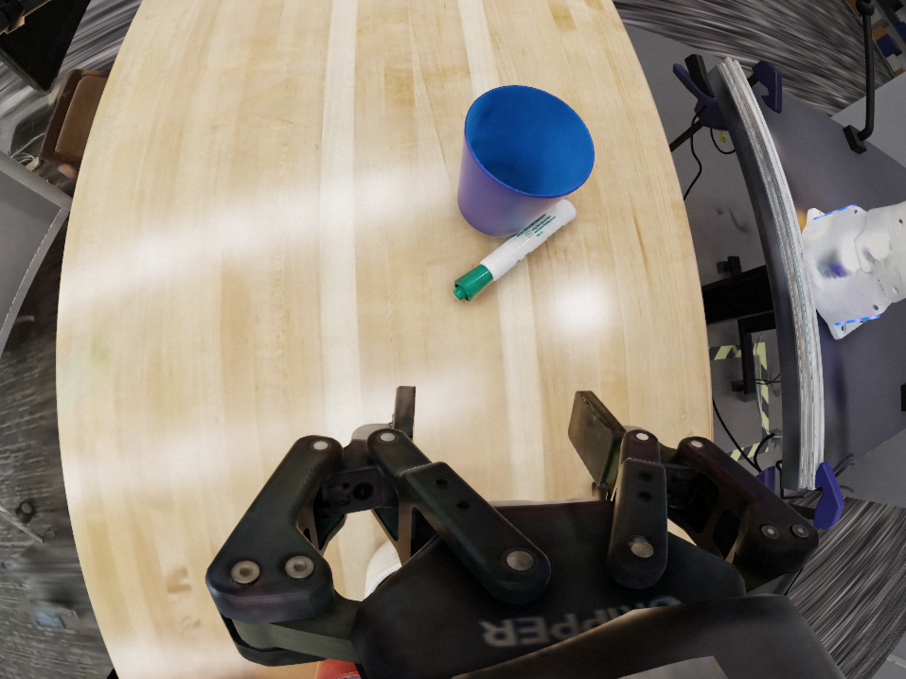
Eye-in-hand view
Input: Report the blue cup seen at (512, 184)'s offset above or below the gripper's aim line in the gripper's frame. Answer in mm.
Output: up by 100 mm
Input: Align with the spot at pixel (541, 490): left or right?
Output: right
Input: Looking down the gripper's axis, how far ahead of the tips is the white marker seen at (509, 256)? Answer in mm.
Output: 146 mm
Input: To center the gripper on the spot at pixel (186, 529), go left or right?
Output: left
Input: Measure the sideways offset of the blue cup seen at (512, 184) from the jaws. Answer in mm.
Output: right by 45 mm
Input: Where does the white marker seen at (509, 256) sit, left or right, with respect to the gripper?
Output: right
